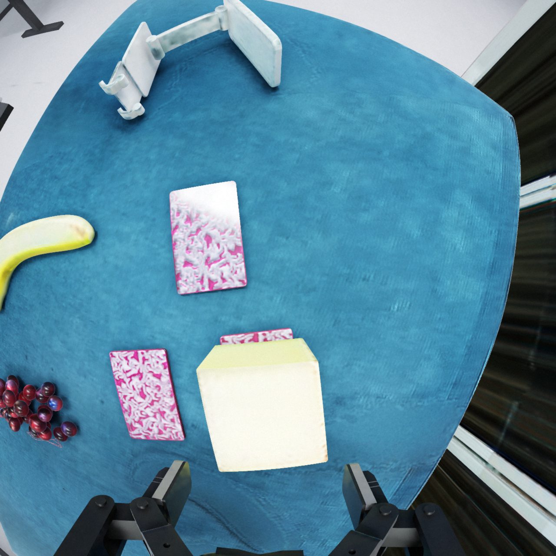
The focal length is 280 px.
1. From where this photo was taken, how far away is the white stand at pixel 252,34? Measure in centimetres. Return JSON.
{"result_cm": 18}
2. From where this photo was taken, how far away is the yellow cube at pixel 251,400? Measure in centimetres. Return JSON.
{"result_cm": 15}
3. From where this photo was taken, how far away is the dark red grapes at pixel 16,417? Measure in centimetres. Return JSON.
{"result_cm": 18}
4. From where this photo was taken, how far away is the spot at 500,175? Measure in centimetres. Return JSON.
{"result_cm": 23}
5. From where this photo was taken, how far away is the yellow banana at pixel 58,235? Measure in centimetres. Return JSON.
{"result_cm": 20}
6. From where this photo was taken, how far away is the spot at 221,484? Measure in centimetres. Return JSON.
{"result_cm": 22}
